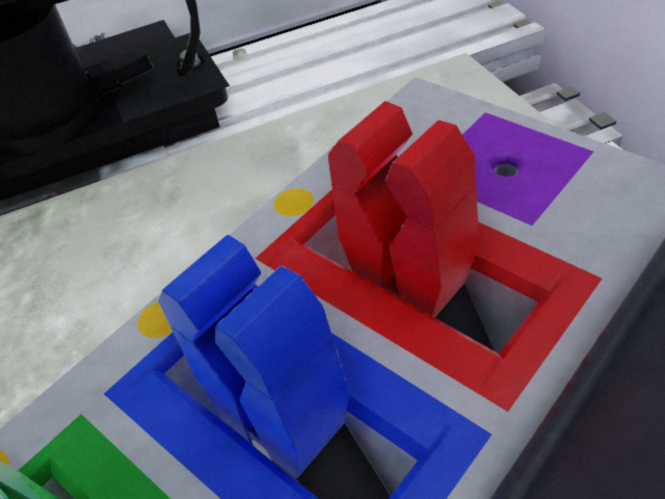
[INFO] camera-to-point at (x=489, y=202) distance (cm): 17.1
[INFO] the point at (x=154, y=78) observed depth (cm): 37.7
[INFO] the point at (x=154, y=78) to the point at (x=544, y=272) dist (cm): 28.9
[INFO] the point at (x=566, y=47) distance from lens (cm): 39.9
